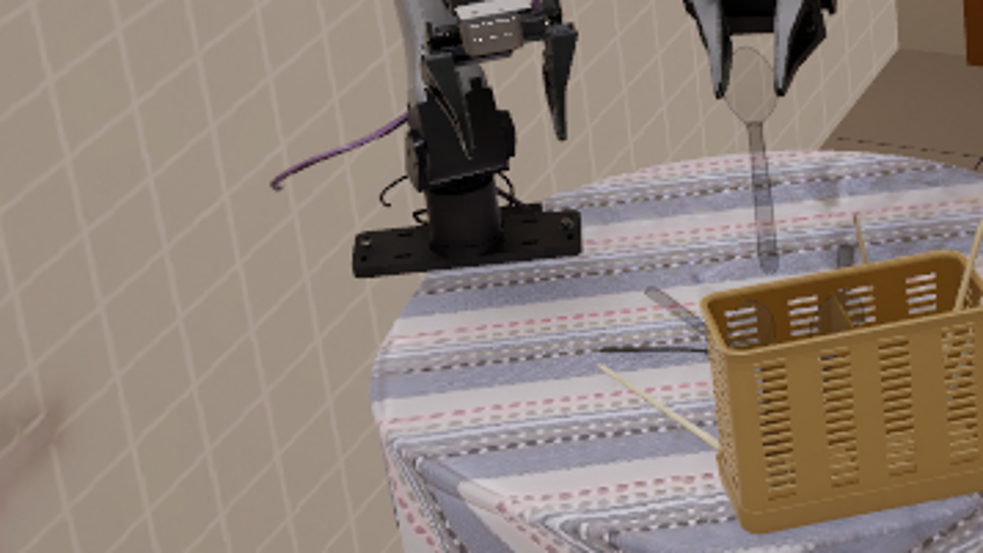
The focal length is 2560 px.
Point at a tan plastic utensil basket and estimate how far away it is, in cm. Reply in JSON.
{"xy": [863, 463], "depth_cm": 181.5}
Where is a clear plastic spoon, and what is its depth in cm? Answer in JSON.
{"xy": [755, 86], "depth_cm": 169.9}
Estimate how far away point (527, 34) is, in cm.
183.8
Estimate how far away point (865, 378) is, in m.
1.790
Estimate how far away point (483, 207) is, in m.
2.188
